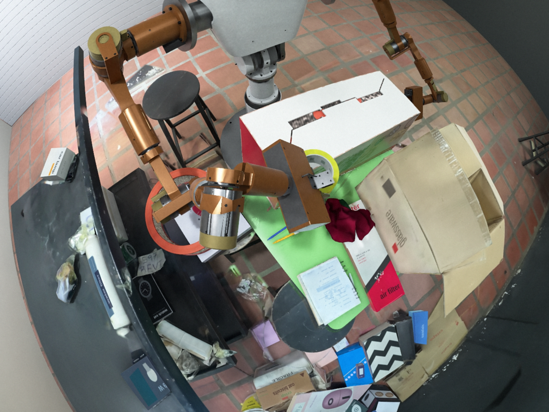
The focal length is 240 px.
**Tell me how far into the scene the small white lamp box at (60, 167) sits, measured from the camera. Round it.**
0.52 m

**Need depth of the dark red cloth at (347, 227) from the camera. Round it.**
0.81 m

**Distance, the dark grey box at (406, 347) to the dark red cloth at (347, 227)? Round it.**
1.17 m

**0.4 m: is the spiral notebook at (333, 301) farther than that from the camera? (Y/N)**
Y

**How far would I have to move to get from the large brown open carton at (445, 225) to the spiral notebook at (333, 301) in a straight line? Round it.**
0.46 m

